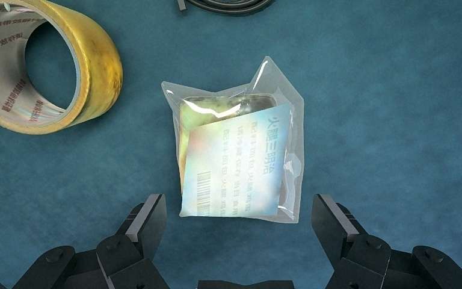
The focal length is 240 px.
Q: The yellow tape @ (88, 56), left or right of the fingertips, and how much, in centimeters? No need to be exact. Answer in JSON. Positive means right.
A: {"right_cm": -10}
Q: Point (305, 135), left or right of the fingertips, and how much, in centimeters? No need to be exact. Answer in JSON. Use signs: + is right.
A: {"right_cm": 6}
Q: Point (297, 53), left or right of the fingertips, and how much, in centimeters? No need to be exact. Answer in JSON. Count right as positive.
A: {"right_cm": 5}
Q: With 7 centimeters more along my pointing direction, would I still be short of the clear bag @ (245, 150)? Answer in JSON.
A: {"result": false}
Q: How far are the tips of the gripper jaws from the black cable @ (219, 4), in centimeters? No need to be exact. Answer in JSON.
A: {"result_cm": 15}
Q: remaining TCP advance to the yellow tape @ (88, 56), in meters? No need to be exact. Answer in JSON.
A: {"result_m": 0.04}
